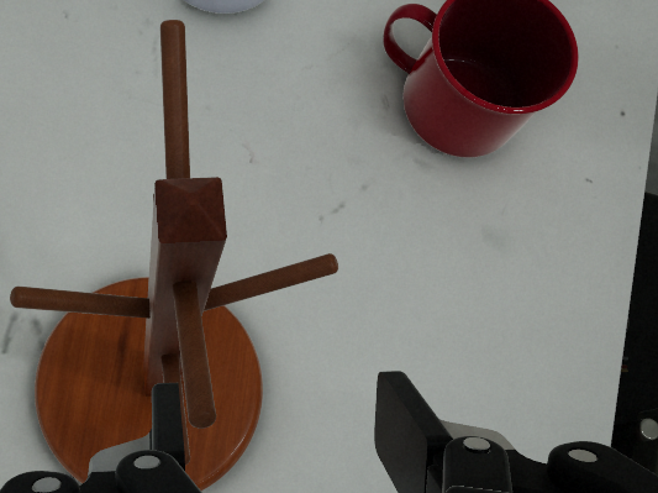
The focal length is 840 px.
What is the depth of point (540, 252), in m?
0.615
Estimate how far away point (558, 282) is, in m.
0.610
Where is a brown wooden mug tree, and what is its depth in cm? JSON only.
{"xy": [224, 394], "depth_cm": 54.6}
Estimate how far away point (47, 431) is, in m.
0.530
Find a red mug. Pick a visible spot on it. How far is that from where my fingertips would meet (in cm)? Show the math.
Where the fingertips would meet: pixel (276, 409), depth ~ 20.9 cm
Red mug: pixel (456, 114), depth ~ 57.8 cm
Forward = object depth - fingertip depth = 57.8 - 20.9 = 36.9 cm
Right of the fingertips ~ 15.2 cm
Down from the fingertips ~ -14.1 cm
Distance = sqrt(forward**2 + right**2 + down**2) = sqrt(36.9**2 + 15.2**2 + (-14.1)**2) = 42.3 cm
